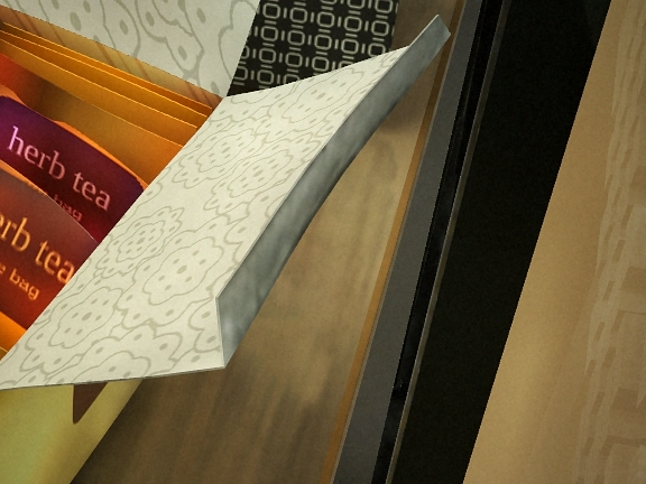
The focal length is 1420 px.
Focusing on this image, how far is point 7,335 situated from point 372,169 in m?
0.151

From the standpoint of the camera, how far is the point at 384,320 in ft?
4.688

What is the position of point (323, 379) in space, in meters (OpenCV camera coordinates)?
(0.000, 0.038, 0.396)

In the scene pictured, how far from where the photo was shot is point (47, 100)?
0.360 metres

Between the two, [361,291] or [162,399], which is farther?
[361,291]

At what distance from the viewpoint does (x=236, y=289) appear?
0.244 metres

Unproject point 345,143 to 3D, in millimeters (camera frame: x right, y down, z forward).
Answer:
(4, -19, 273)

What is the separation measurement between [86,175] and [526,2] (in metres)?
0.468

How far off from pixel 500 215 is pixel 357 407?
26.35 inches

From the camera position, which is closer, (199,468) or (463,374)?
(199,468)

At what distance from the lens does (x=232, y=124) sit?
13.29 inches

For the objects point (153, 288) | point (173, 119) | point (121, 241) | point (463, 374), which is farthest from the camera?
point (463, 374)

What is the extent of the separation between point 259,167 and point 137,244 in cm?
3.1

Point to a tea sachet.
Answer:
[202,110]

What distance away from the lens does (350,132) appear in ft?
0.899

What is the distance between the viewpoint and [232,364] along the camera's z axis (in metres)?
0.396

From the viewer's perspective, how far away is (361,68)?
324 mm

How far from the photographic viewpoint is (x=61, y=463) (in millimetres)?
346
